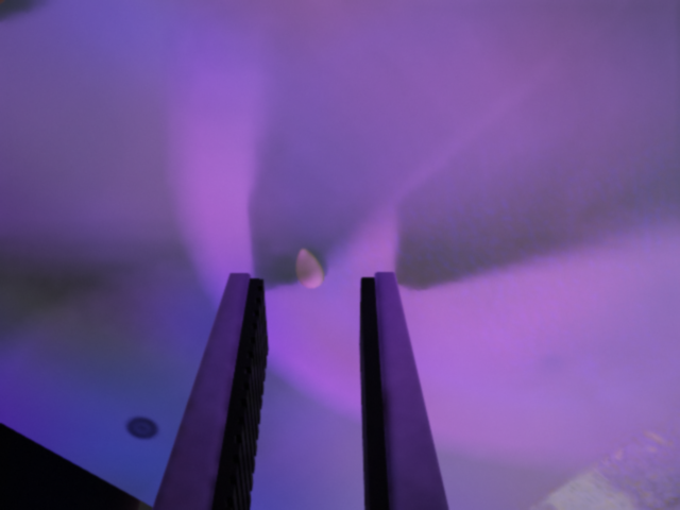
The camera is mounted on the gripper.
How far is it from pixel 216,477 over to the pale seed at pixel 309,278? Roughly 2.8 inches
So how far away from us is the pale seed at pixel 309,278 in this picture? Roughly 7.2 inches
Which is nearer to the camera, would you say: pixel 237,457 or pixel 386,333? Pixel 237,457
